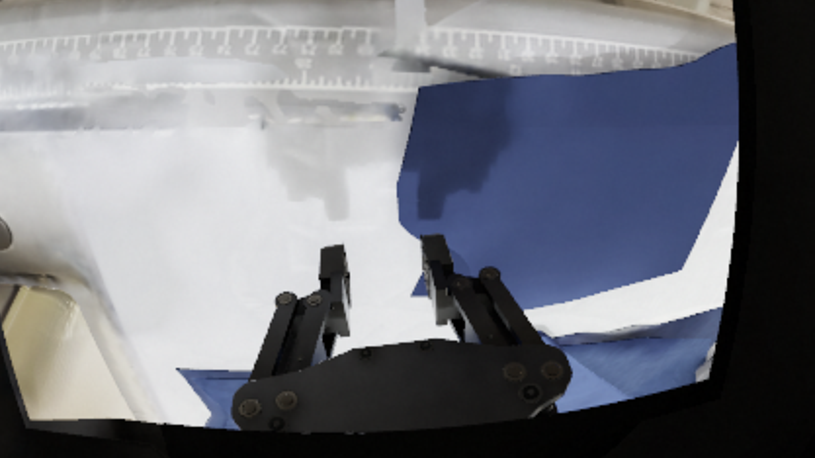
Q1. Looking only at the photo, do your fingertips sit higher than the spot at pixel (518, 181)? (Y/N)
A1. N

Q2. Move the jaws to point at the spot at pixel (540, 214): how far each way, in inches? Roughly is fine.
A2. 3 to the right, 0 up

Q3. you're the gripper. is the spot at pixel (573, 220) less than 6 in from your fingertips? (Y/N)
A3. Y

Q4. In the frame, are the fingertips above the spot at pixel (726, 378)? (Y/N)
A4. Y

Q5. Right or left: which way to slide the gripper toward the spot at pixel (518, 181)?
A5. right

